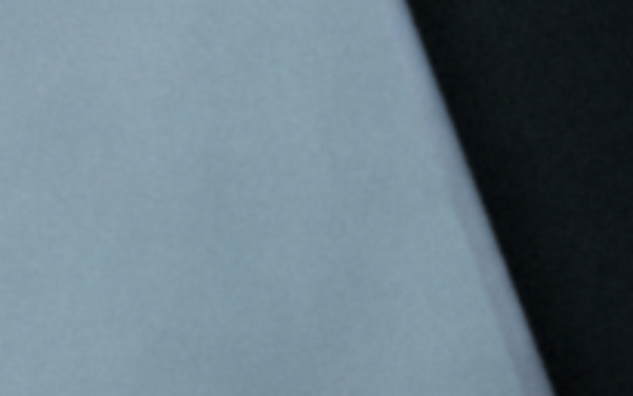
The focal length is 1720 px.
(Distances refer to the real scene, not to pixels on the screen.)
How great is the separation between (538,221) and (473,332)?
0.01 meters

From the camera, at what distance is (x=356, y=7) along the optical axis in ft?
0.50

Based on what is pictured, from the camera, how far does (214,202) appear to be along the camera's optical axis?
0.15m

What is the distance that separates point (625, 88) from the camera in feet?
0.51

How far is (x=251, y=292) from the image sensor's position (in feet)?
0.48

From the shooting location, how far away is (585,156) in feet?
0.50

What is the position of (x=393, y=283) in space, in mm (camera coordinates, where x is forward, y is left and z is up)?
(145, -6, -7)

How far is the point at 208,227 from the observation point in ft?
0.48

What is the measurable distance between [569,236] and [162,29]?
4.0 cm

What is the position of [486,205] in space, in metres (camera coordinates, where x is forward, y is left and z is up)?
(0.153, -0.015, -0.001)

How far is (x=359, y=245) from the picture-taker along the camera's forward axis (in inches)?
5.74

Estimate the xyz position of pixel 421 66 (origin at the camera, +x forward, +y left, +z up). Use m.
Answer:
(0.150, -0.009, 0.011)

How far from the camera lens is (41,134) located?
150 millimetres

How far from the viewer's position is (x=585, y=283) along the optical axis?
0.15m
